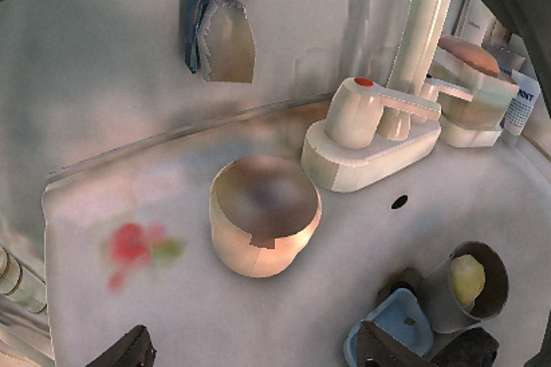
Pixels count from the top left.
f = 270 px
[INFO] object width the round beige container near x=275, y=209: 6 cm
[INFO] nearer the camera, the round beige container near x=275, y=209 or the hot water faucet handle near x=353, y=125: the round beige container
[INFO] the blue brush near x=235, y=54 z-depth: 14 cm
